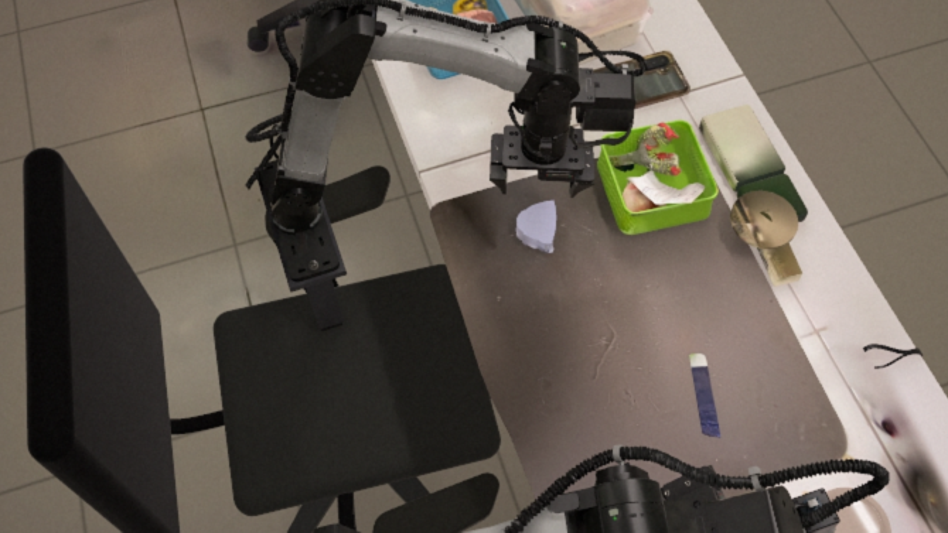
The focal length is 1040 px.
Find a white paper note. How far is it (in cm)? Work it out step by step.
Position in the image: (692, 191)
Opposite edges: (627, 178), (694, 198)
Span in the image = sqrt((694 - 627)**2 + (198 - 178)**2) = 70 px
True span ~ 9.6 cm
Distance = focal length * true span / span in the image = 1040 * 9.6 / 70 = 142.6 cm
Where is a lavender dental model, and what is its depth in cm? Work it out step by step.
Position in the image: (535, 218)
Opposite edges: (536, 203), (536, 248)
Span in the image = 248 - 203 = 45 px
True span ~ 6.4 cm
Distance = focal length * true span / span in the image = 1040 * 6.4 / 45 = 147.9 cm
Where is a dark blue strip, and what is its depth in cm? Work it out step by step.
Position in the image: (711, 417)
Opposite edges: (697, 353), (711, 436)
Span in the image = sqrt((711 - 697)**2 + (436 - 353)**2) = 84 px
True span ~ 11.1 cm
Distance = focal length * true span / span in the image = 1040 * 11.1 / 84 = 137.4 cm
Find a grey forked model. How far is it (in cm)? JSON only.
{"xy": [645, 146], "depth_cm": 147.4}
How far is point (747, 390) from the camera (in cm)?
133.9
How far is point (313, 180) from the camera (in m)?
1.332
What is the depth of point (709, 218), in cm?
147.6
